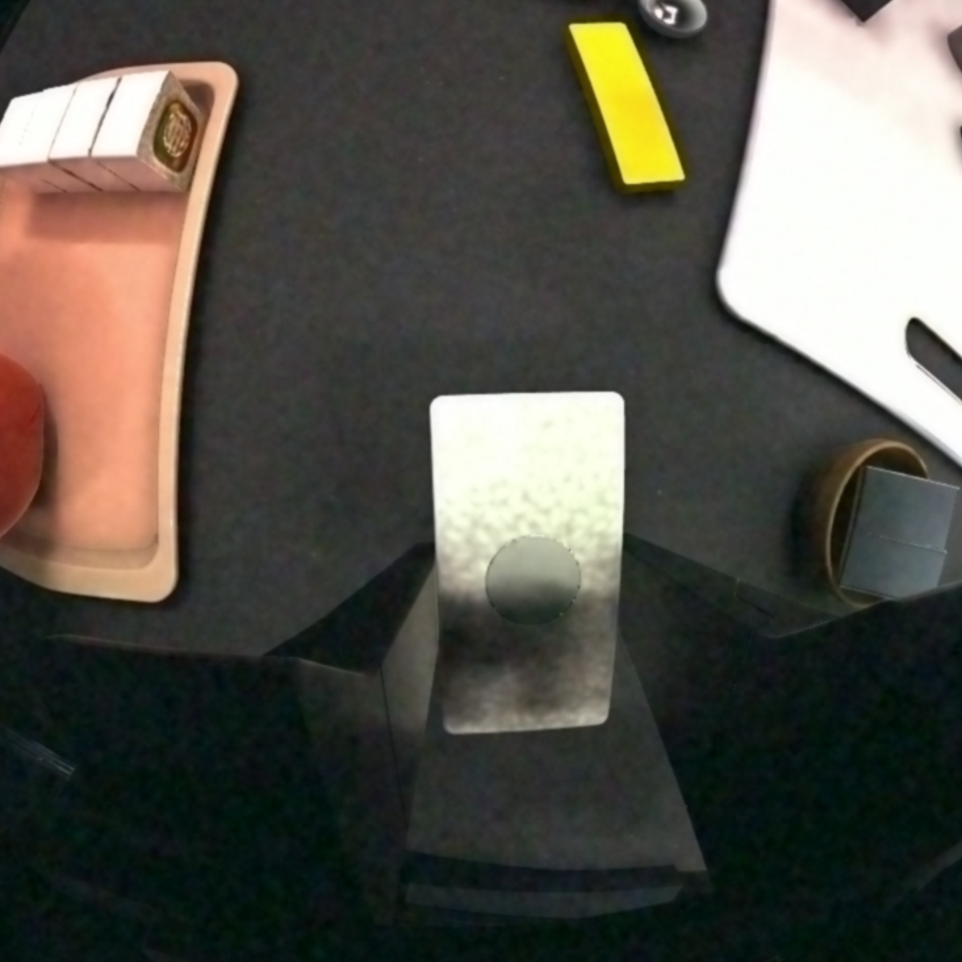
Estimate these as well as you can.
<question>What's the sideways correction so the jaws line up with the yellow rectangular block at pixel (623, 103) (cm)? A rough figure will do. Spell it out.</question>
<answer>five centimetres right</answer>
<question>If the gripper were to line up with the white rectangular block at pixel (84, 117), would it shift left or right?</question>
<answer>left</answer>
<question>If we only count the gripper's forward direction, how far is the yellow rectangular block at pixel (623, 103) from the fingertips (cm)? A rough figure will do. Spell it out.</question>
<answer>nine centimetres</answer>
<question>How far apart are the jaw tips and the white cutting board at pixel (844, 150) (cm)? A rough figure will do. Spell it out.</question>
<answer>twenty-three centimetres</answer>
